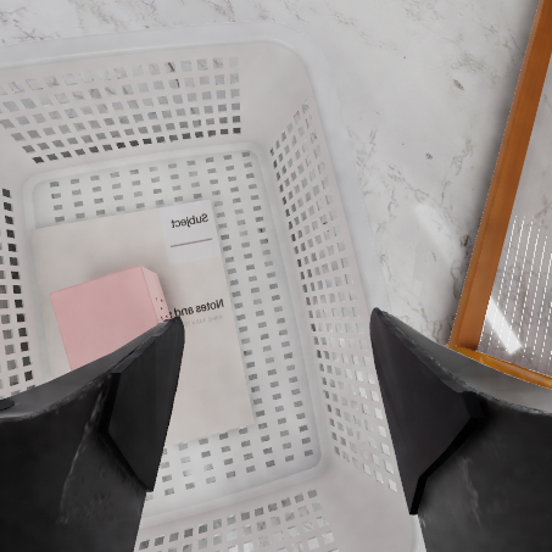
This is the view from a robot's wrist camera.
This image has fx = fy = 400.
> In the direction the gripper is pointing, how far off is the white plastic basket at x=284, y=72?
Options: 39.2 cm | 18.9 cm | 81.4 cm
18.9 cm
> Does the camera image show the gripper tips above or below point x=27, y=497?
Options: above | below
above
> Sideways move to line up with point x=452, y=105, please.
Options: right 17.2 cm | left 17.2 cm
right 17.2 cm
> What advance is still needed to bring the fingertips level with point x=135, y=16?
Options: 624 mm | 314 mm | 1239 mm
314 mm
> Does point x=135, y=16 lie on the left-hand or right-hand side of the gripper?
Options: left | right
left
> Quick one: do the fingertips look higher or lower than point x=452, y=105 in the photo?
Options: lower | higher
lower
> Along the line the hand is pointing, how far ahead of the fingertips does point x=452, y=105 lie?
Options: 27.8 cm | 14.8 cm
27.8 cm
